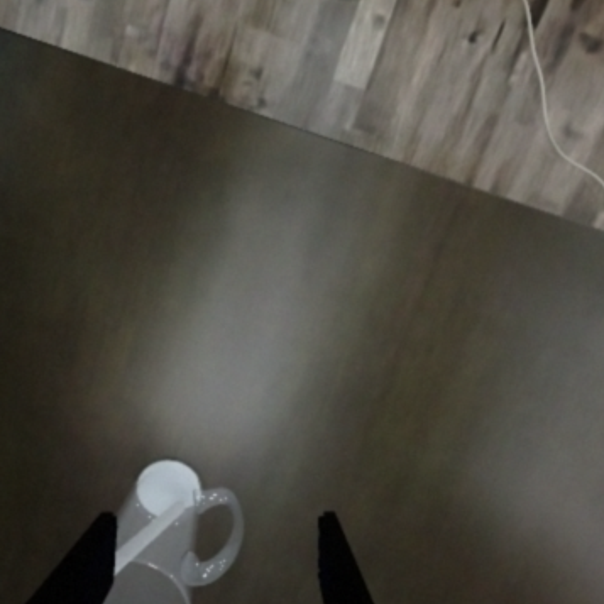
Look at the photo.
The approach-axis offset between the TCP and point (49, 307) is 6.7 inches.
Point (437, 462) lies to the gripper's right.
Ignoring sideways offset, point (437, 462) is ahead of the fingertips along the approach axis by 8.1 inches.
The planar move that aligns the end effector with point (49, 307) is 6.7 inches to the left and 3.2 inches up.
The fingertips would draw level with point (469, 506) after a forward move of 8.5 inches.
